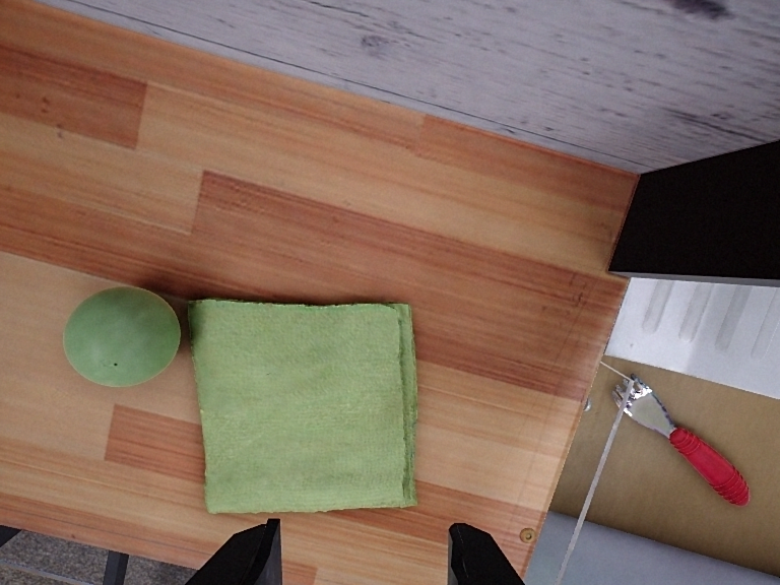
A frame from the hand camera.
How far is the red handled fork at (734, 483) from where the fingertips are?
(A) 32.0 cm
(B) 18.4 cm
(A) 32.0 cm

To center the gripper's aim on the green ball, which vertical direction in the camera picture?
(A) up
(B) down
(A) up

Before grasping the green towel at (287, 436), does the gripper need to go left?
(A) No
(B) Yes
(B) Yes

how far should the hand go to the side and up or down to be in front of the spot at (16, 384)
(A) 17.1 cm left, 2.4 cm down
(B) 17.1 cm right, 2.4 cm up
(C) 17.1 cm left, 2.4 cm up
(D) 17.1 cm right, 2.4 cm down
(C) 17.1 cm left, 2.4 cm up

Lining up with the spot at (374, 121) — what's the left/right and up/down move for the gripper?
(A) 0.1 cm right, 14.4 cm down
(B) 0.1 cm right, 14.4 cm up
(B) 0.1 cm right, 14.4 cm up

Left or right: which way must the jaws travel to line up with the green ball?
(A) left
(B) right
(A) left

so is the spot at (238, 346) left of the tool tip or what
(A) No
(B) Yes
(B) Yes

In the wrist-mounted camera's picture, how far above or below the tool's aim does the spot at (238, 346) appear?
(A) 4.5 cm down
(B) 4.5 cm up
(B) 4.5 cm up

